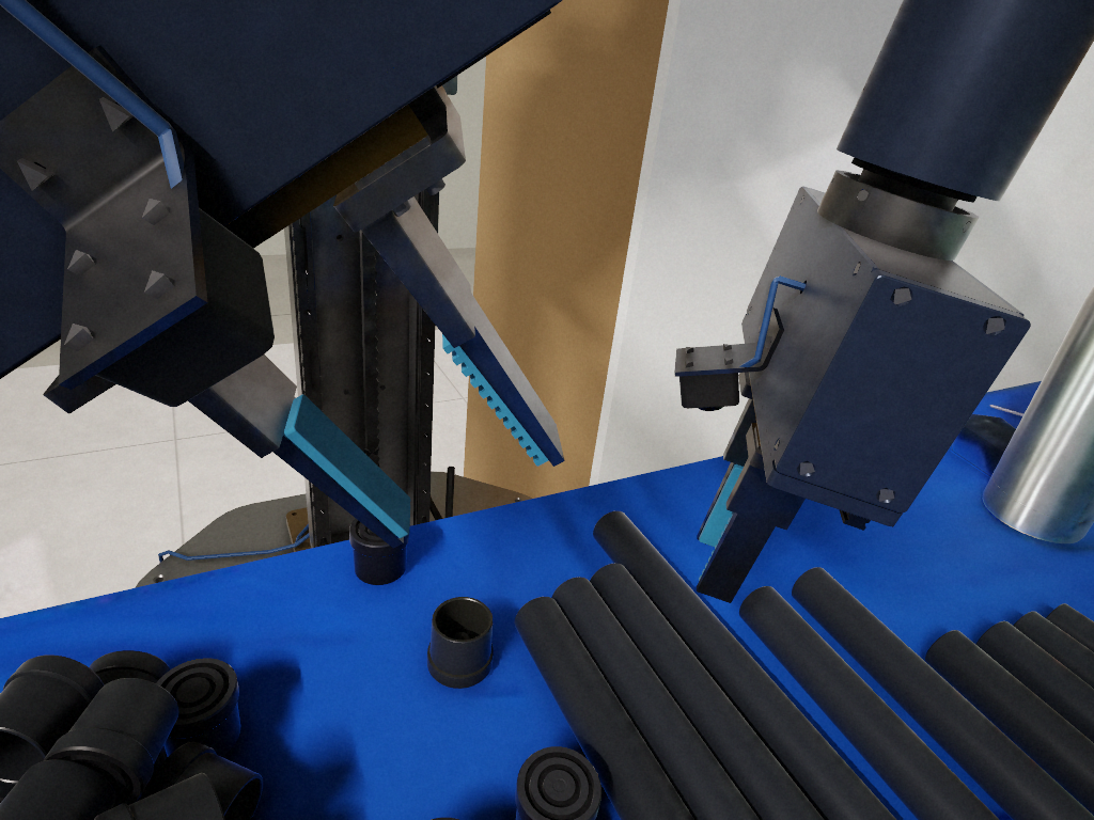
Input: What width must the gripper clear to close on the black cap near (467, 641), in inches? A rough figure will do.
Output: 1
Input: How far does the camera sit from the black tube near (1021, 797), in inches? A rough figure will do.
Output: 11
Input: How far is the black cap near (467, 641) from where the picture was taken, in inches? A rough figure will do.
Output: 12
